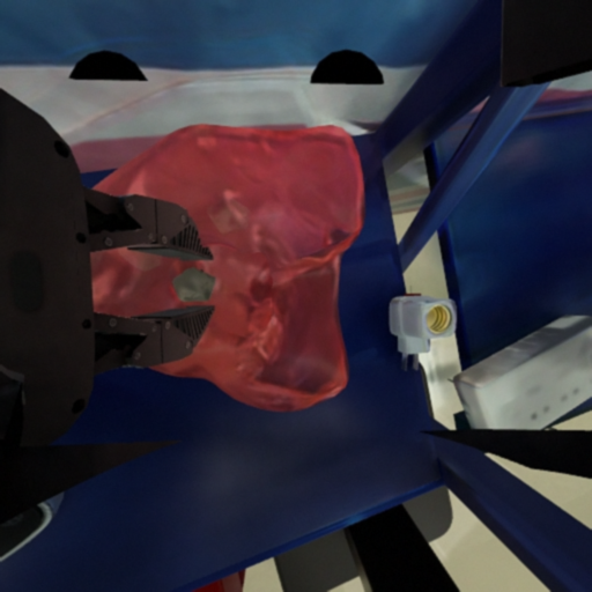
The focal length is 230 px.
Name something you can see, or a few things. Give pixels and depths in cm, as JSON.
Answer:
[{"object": "white plug", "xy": [417, 327], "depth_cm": 20.5}]

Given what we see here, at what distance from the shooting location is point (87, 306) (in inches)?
2.60

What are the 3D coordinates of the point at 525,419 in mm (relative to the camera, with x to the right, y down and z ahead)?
(236, 127, 236)

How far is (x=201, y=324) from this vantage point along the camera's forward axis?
0.17m

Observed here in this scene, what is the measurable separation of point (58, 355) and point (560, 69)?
3.72 inches

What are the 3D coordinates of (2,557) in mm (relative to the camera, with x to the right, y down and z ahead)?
(-229, 205, 179)

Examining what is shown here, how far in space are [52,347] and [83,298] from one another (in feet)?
0.05

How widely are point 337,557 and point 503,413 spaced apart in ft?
2.60

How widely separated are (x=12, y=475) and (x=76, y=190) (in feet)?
0.26

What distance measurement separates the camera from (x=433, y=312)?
0.743 ft

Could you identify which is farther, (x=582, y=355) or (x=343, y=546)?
(x=343, y=546)

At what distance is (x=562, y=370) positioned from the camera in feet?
0.80

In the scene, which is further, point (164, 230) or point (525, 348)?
point (525, 348)

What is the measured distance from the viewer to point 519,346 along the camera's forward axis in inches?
10.29

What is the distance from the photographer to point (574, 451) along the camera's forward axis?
0.036ft

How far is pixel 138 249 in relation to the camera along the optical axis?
133 millimetres

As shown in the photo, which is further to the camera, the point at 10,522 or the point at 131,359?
the point at 10,522

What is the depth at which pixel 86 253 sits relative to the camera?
0.07 metres
